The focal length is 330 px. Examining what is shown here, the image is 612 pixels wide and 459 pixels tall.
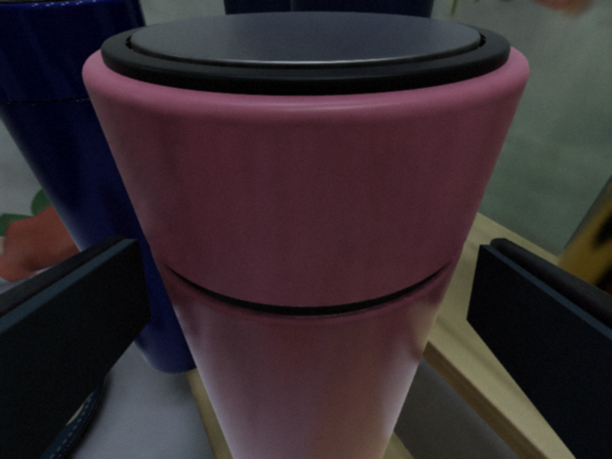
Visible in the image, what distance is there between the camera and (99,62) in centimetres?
4.1

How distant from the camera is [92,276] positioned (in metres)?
0.060

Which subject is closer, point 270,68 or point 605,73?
point 270,68

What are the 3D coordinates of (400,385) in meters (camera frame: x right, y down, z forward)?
(0.020, 0.033, 0.069)

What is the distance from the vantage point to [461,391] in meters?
0.130

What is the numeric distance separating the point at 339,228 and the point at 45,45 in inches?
4.99

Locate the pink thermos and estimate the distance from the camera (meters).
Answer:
(256, 366), 0.054 meters

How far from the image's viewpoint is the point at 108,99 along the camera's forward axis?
3.4 centimetres

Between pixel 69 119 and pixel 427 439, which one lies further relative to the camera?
pixel 427 439

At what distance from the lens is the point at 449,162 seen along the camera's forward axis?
1.35 inches

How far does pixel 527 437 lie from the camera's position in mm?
109

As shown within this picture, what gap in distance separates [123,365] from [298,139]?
1.175 feet

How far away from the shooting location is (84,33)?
109mm

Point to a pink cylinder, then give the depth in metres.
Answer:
(292, 160), 0.030 metres

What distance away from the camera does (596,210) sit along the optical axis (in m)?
0.102

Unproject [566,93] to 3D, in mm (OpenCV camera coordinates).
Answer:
(149, -77, 188)

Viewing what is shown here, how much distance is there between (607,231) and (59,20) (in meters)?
0.178

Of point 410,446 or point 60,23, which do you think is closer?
point 60,23

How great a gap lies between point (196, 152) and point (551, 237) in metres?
0.256
